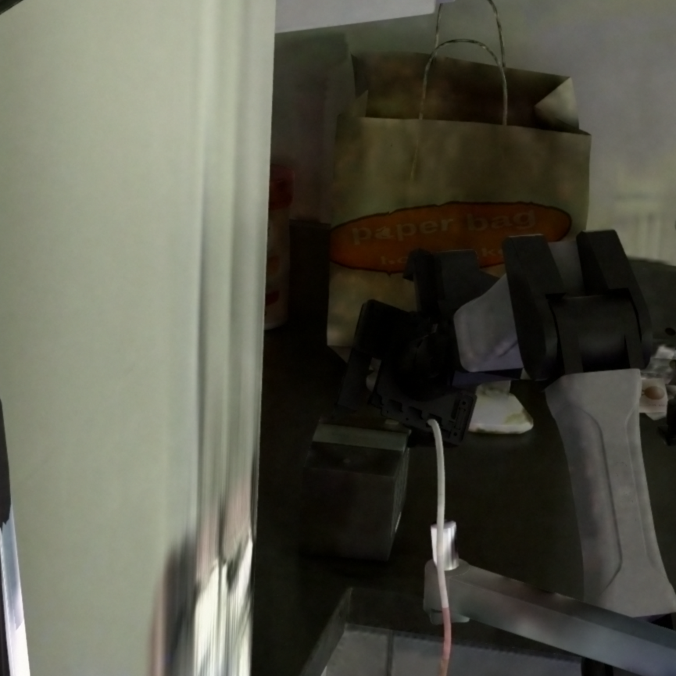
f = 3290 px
How far from the camera would you say the small dark box at column 333, row 522 is? [m] Roughly is fine. Leave out the unit. 3.0
Which of the surface at column 262, row 201 and the surface at column 39, row 439 is at the greater distance from the camera? surface at column 262, row 201
Estimate how far from the lens the surface at column 27, row 69 is. [m] Roughly is fine. Leave out the unit. 1.5
